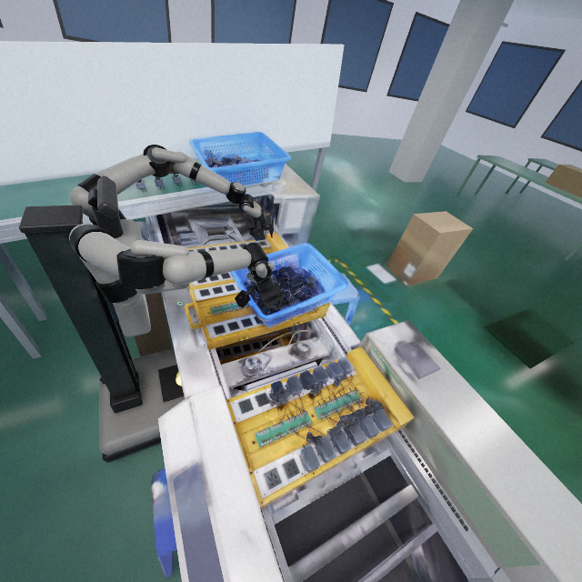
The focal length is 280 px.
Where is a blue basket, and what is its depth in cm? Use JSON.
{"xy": [307, 289], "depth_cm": 119.3}
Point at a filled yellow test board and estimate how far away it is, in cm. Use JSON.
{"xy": [274, 425], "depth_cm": 86.7}
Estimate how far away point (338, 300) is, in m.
1.802
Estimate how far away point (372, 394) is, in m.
1.003
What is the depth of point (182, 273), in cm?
58.0
